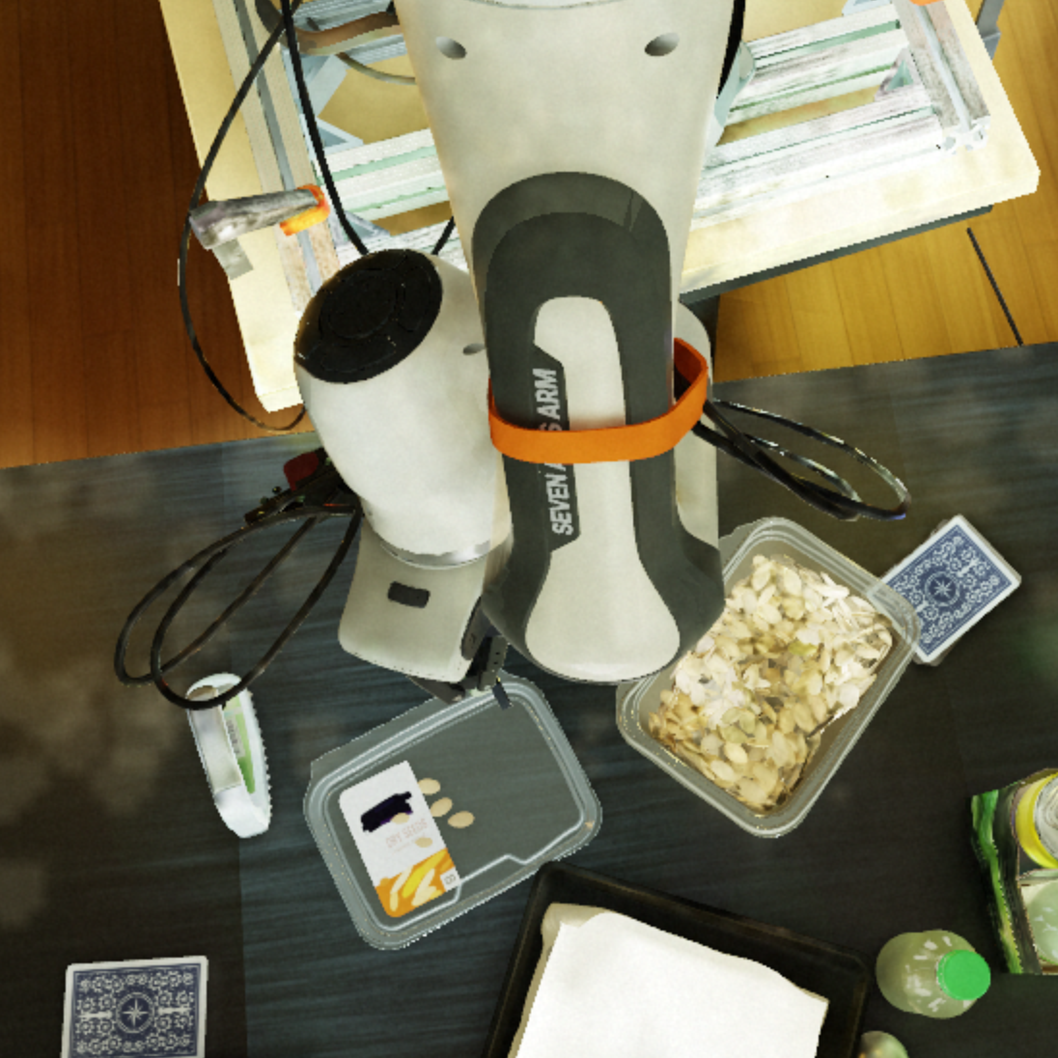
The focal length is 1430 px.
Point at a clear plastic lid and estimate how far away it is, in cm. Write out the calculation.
Location: (352, 802)
Opposite edges: (328, 869), (568, 743)
Apparent size = √((568 − 328)² + (869 − 743)²) = 271 px
Actual size ≈ 17.3 cm
Depth = focal length × actual size ÷ apparent size = 1430 × 17.3 ÷ 271 = 91.3 cm
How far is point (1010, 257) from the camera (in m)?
1.90
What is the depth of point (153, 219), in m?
1.89
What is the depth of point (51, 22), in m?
1.98
